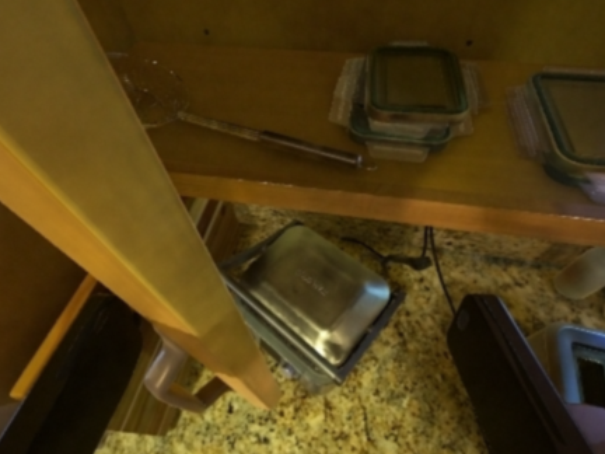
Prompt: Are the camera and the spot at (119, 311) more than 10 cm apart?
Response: no

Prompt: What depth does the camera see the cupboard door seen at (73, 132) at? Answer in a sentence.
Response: The cupboard door seen at (73, 132) sits about 3.8 cm away.

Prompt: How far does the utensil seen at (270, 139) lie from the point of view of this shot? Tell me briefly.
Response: 37.6 cm, roughly.

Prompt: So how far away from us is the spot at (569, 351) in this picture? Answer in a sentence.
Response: The spot at (569, 351) sits about 54.5 cm away.

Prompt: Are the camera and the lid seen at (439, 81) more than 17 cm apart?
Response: yes

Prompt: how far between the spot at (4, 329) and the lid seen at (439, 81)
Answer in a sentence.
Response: It comes to 66.1 cm.

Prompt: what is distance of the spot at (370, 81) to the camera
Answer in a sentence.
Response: The camera is 39.2 cm from the spot at (370, 81).

